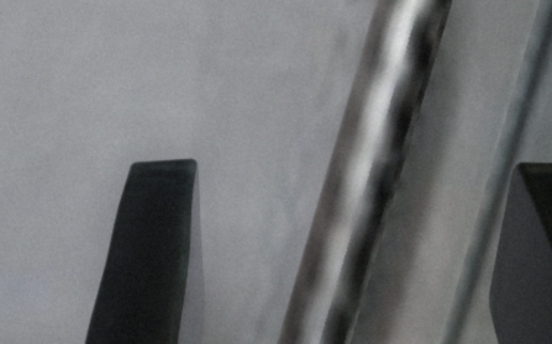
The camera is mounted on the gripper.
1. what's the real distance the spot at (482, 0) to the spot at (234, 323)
7.4 cm
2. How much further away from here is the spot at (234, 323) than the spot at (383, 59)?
3.9 cm
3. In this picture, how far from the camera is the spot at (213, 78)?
12.3 cm
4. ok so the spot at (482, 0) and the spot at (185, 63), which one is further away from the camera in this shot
the spot at (482, 0)
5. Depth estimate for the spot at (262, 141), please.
13.3 cm
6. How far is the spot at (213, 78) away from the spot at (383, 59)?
3.1 cm
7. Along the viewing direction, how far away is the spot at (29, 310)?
11.1 cm
